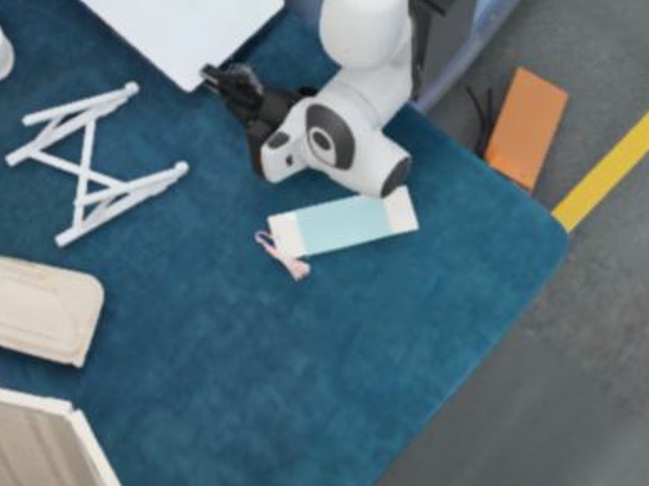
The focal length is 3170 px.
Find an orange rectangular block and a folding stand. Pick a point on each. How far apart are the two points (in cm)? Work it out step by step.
Orange rectangular block: pixel (536, 117), depth ≈ 532.0 cm
Folding stand: pixel (101, 212), depth ≈ 451.3 cm
Difference across the image ≈ 68.6 cm
Depth difference = 532.0 − 451.3 = 80.7 cm
Straight-line distance = √(difference across the image² + depth difference²) = √(68.6² + 80.7²) = 105.9 cm
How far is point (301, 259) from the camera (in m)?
4.515
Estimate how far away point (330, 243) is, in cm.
451.9
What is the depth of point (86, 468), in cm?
381.7
